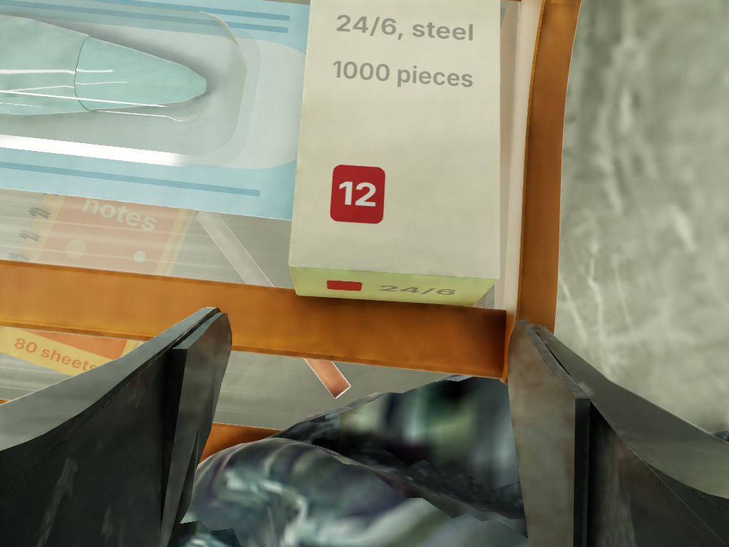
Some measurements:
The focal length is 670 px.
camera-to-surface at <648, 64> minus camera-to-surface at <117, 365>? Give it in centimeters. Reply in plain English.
27.9 cm more distance.
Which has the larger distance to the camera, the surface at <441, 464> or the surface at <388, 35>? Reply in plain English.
The surface at <441, 464> sits farther back.
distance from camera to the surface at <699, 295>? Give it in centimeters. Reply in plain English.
35.4 cm from the camera.
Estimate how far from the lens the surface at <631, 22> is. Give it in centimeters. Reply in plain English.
Depth: 39.2 cm.
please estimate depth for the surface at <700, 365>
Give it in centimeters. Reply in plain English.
It's 34.5 cm away.
